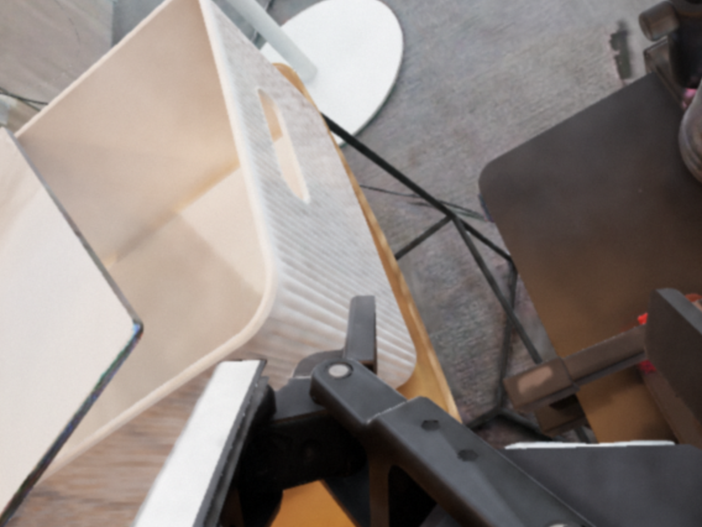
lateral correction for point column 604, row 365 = Right
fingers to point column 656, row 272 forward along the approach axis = 13.2 cm
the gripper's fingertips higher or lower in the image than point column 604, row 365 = Higher
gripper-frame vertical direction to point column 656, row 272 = Down
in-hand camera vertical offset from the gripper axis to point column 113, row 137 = Up 0.6 cm
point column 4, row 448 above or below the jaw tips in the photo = Below
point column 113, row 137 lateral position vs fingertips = Left 27.1 cm
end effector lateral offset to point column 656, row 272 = Right 11.3 cm
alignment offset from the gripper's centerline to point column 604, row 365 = Right 6.7 cm, down 7.0 cm
